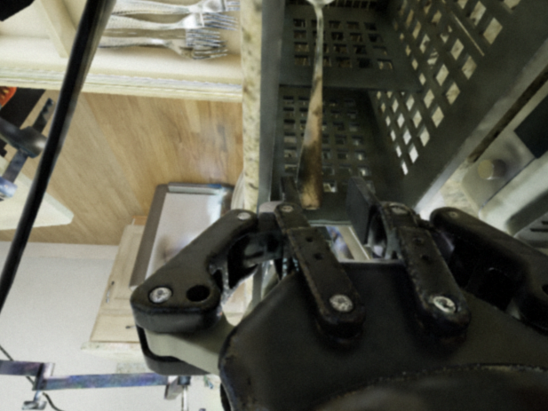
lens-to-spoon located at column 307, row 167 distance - 16.7 cm
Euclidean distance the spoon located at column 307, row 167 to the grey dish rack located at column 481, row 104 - 8.2 cm
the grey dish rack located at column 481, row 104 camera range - 12.4 cm
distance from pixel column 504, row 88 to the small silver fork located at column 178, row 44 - 33.9 cm
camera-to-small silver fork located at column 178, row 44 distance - 34.7 cm
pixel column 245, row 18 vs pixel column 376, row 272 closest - pixel column 376, row 272
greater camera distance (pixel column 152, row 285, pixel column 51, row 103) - pixel column 51, row 103
